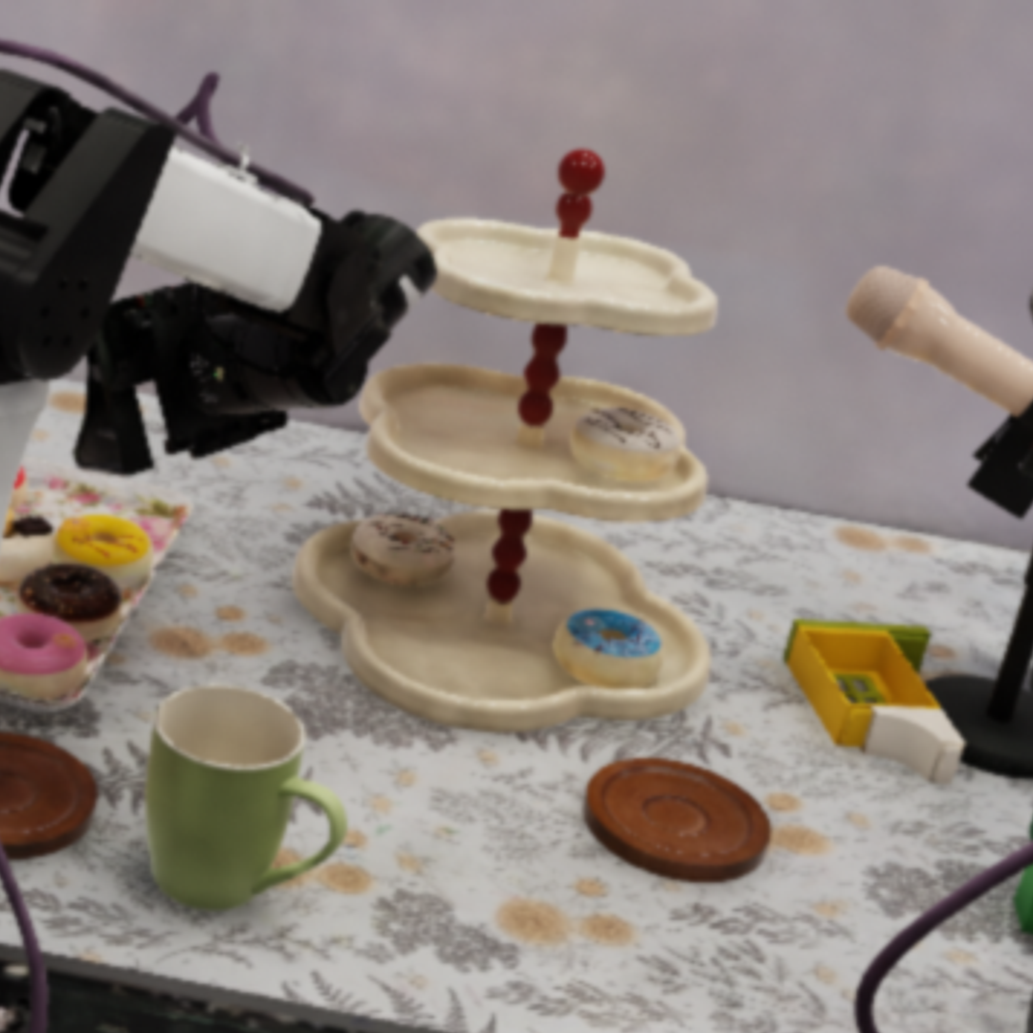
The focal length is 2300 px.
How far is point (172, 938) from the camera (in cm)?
122.4
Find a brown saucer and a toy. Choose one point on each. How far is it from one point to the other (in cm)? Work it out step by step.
Brown saucer: pixel (675, 837), depth ≈ 134.7 cm
Toy: pixel (895, 724), depth ≈ 146.0 cm
Difference in the image plane ≈ 17.3 cm
Depth difference = 146.0 - 134.7 = 11.3 cm
Straight-line distance = √(difference in the image plane² + depth difference²) = √(17.3² + 11.3²) = 20.7 cm
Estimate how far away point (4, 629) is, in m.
1.416
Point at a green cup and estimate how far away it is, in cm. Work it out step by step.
Pixel: (224, 771)
Opposite edges: (173, 692), (271, 888)
Apparent size = √((271 - 173)² + (888 - 692)²) = 219 px
Physical size ≈ 11.8 cm
Distance from the camera = focal length · physical size / apparent size = 2300 · 11.8 / 219 = 123.9 cm
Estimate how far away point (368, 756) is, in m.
1.402
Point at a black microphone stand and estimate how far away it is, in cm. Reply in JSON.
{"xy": [988, 727], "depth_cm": 149.7}
